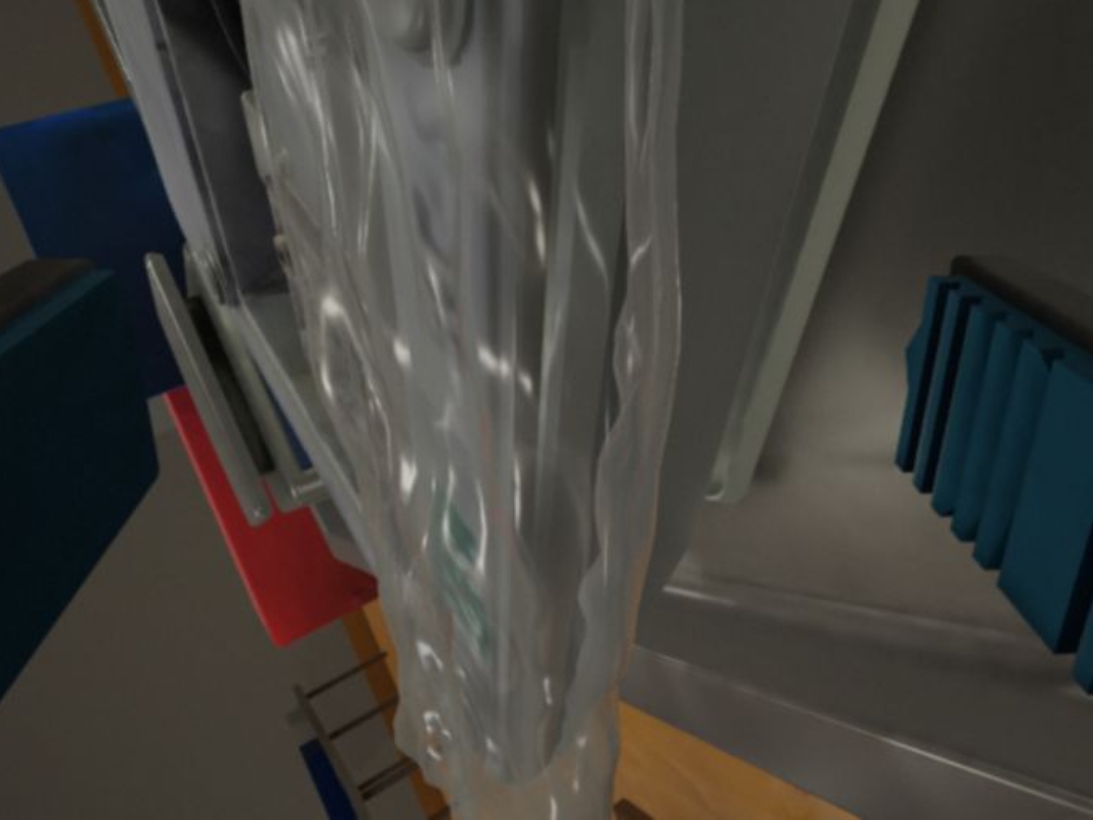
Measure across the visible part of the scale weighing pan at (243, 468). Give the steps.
Physical span: about 22.3 cm
Opposite edges: (146, 254), (263, 523)
Span in pixels = sqrt((263 - 146)^2 + (523 - 254)^2) = 293 px
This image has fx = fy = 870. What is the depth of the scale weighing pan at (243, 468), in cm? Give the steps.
Distance = focal length * physical span / span in pixels = 870 * 22.3 / 293 = 66.2 cm
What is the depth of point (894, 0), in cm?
16.5
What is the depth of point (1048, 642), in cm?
6.4
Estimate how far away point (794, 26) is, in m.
0.123
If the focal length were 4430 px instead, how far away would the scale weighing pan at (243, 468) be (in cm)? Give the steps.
Distance = focal length * physical span / span in pixels = 4430 * 22.3 / 293 = 337.2 cm
